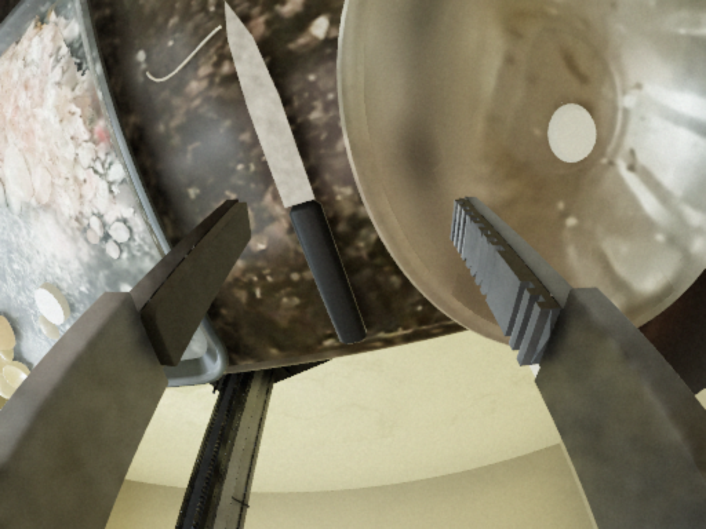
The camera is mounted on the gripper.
In the real scene, the spot at [202, 478] and the knife seen at [272, 119] are separated by 904 mm, point to point.
The range from the camera to the knife seen at [272, 119] is 163 mm.
The spot at [677, 55] lies at a distance from the spot at [578, 97] of about 77 mm.
In this image, the depth of the spot at [622, 258] is roughly 160 mm.
A straight line from the spot at [622, 258] to the spot at [361, 53] would be 183 mm long.
The spot at [472, 221] is at a depth of 77 mm.
